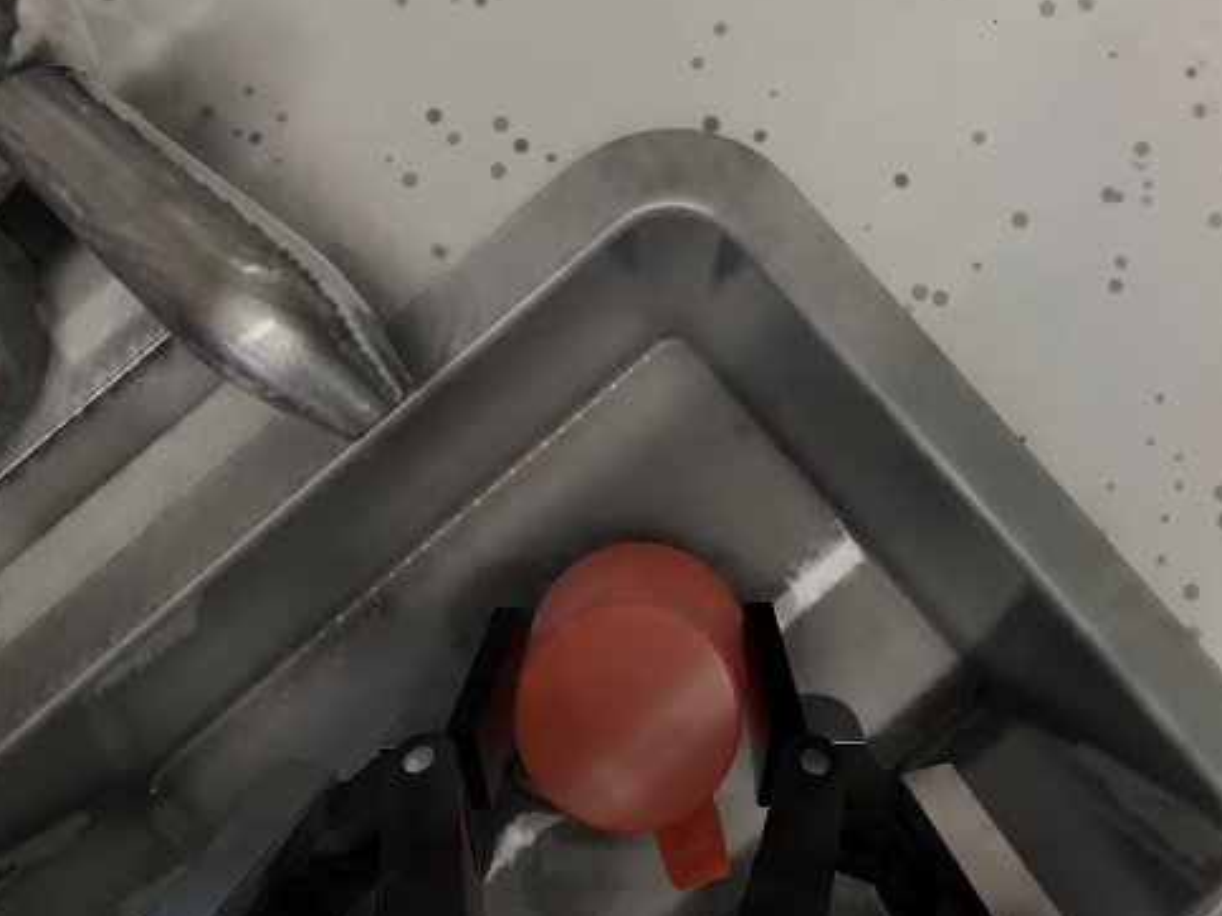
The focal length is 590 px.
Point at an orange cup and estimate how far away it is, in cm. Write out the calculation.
Position in the image: (654, 727)
Edges: (616, 832), (646, 544)
Apparent size = sqrt((646 - 616)^2 + (832 - 544)^2) = 290 px
Real size: about 6.1 cm
Depth = focal length * real size / apparent size = 590 * 6.1 / 290 = 12.4 cm
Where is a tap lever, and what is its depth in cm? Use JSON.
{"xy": [279, 330], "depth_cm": 7.3}
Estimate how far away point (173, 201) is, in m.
0.07
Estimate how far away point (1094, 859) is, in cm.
12.0
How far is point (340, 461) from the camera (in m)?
0.10
